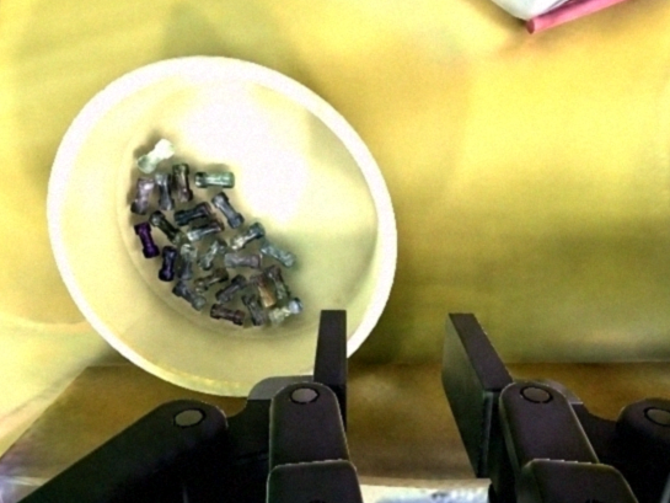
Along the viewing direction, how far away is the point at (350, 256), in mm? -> 217mm
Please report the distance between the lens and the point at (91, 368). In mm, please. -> 247mm
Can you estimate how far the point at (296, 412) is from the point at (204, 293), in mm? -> 157mm
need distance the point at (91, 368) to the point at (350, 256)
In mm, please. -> 142mm
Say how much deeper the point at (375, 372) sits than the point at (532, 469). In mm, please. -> 165mm
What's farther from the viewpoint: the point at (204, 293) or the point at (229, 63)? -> the point at (204, 293)
